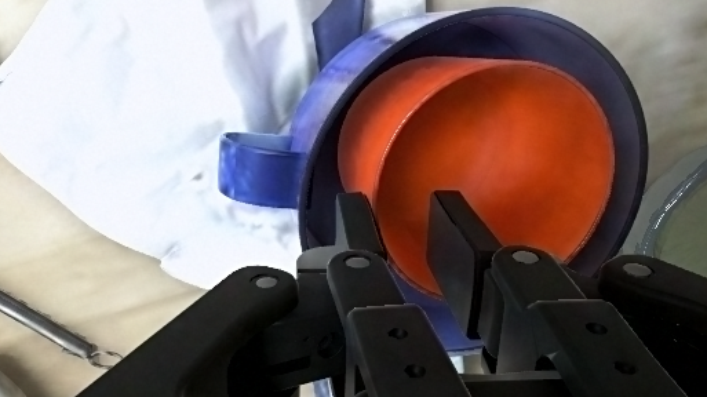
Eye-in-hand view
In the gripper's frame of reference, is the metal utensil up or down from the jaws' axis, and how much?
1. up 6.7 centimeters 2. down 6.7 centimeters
2.
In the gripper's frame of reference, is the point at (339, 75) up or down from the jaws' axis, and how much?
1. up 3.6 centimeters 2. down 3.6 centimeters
1.
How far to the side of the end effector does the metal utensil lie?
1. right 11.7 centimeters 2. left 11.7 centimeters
2.
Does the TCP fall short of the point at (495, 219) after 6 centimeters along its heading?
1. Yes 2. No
2.
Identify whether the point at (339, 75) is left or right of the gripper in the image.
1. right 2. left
2.
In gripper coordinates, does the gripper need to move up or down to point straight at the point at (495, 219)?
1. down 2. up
1.
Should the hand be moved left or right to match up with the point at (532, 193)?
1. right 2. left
1.
